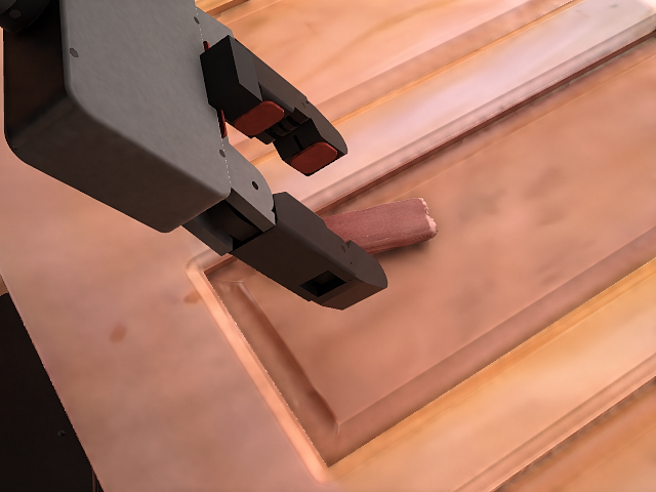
Given pixel <45, 107> and pixel <357, 330>, return the one farther from the camera.
Pixel <357, 330>.
is pixel <357, 433> more distant from the lens than pixel <540, 7>
No.
How far away from the viewer does pixel <492, 253> sit?
66.4 centimeters.
What's the range from the camera to pixel <260, 138>?
61.2 centimeters.
I'd like the distance from the camera to pixel <59, 352>.
61.3 centimeters.
